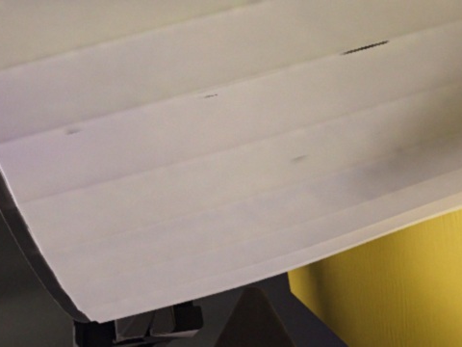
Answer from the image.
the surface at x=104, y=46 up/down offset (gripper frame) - up by 6.0 cm
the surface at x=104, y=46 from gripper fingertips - 7.6 cm
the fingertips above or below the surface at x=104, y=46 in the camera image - below
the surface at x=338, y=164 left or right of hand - right
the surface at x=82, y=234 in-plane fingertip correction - left by 4.8 cm, up by 1.0 cm
